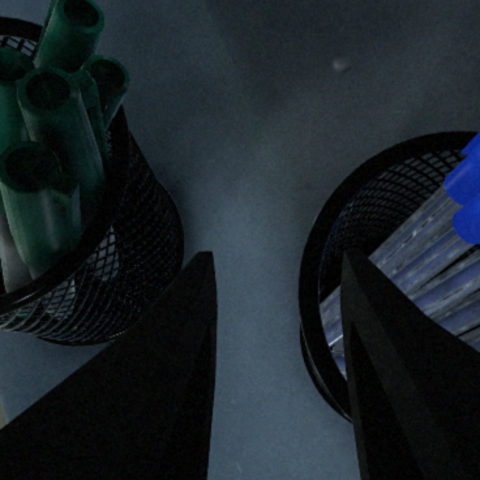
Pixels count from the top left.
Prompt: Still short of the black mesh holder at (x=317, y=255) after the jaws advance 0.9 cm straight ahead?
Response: yes

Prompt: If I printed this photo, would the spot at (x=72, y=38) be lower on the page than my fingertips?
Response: No.

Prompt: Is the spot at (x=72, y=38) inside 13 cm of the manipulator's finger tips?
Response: yes

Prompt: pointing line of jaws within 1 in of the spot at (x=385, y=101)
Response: no

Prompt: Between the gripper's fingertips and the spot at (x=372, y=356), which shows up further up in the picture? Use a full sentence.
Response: In the picture, the gripper's fingertips appear further up.

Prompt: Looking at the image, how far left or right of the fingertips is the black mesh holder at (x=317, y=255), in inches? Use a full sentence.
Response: The off-center distance of the black mesh holder at (x=317, y=255) from the gripper centerline is 0.4 in right.

